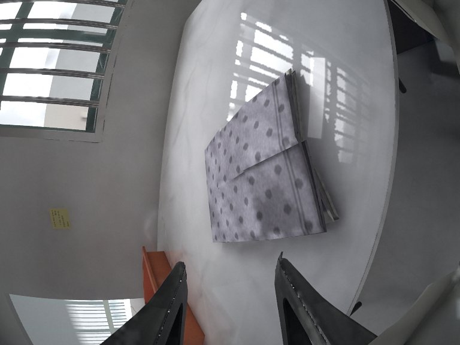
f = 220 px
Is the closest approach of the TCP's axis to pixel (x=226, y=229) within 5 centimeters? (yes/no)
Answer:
no
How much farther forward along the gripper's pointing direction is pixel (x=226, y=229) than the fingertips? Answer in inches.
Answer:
about 5.8 inches
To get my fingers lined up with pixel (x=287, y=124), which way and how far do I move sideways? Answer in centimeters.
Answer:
5.2 centimeters to the right
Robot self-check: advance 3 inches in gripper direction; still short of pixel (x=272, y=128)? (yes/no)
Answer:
yes
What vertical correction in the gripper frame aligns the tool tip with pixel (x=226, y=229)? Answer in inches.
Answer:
4.1 inches down
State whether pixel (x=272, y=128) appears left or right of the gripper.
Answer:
right
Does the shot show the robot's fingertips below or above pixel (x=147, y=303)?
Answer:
above
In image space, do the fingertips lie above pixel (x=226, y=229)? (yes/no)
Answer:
no
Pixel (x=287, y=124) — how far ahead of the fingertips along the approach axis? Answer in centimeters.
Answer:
about 11.3 centimeters
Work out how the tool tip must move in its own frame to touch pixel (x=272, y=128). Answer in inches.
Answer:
1.7 inches to the right / 1.4 inches up / 5.0 inches forward
